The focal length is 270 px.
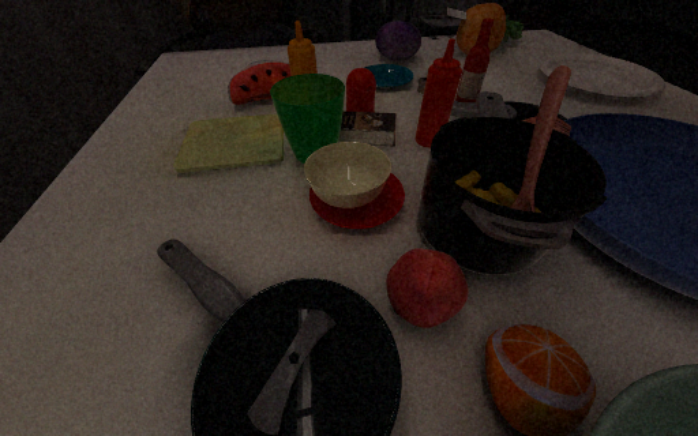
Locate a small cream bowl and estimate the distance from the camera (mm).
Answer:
(353, 175), 290 mm

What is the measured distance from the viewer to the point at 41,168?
546mm

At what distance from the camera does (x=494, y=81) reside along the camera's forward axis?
1.568 ft

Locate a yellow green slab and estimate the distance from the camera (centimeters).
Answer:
[216, 151], 33.0 centimeters

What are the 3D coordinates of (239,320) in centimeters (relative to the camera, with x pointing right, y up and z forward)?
(-6.8, -6.4, 17.0)

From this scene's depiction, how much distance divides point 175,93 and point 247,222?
13.76 inches

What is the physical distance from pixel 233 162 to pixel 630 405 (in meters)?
0.34

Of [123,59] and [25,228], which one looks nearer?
[25,228]

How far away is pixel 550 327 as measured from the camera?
0.640ft

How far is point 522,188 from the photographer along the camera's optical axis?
0.22 metres

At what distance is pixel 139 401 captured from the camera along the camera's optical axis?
169mm

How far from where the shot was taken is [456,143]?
0.24 m

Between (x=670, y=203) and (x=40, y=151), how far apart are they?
3.227 feet

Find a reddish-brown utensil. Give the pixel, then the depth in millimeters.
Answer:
(548,108), 210 millimeters

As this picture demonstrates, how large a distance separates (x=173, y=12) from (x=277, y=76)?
1.62 m

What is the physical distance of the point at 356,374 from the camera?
147 mm

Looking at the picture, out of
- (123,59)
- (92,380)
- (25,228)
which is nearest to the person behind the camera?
(92,380)

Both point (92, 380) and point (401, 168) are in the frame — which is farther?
point (401, 168)

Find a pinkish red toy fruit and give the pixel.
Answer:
(428,300)

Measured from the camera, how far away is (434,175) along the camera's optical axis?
0.20 meters

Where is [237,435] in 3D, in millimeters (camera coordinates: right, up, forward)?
(-53, -103, 130)

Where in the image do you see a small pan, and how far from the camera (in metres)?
(211, 292), 0.190 metres

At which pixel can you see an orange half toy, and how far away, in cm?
[529,390], 13.7 cm
